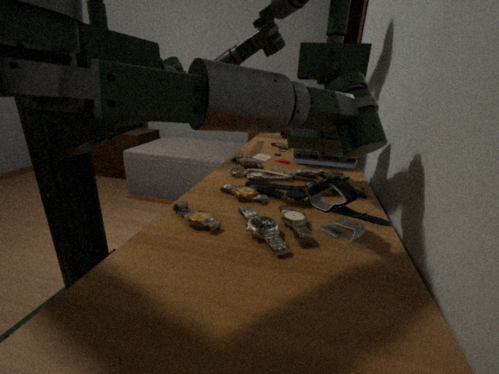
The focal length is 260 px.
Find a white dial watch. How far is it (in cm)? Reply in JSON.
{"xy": [291, 215], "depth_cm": 38.8}
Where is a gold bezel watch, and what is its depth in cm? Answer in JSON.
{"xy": [246, 191], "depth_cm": 46.2}
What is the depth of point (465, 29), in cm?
27.2
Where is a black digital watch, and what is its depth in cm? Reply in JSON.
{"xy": [330, 182], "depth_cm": 34.3}
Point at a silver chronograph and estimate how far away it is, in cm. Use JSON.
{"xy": [263, 228], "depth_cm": 34.2}
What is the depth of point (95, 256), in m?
1.00
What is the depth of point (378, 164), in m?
0.53
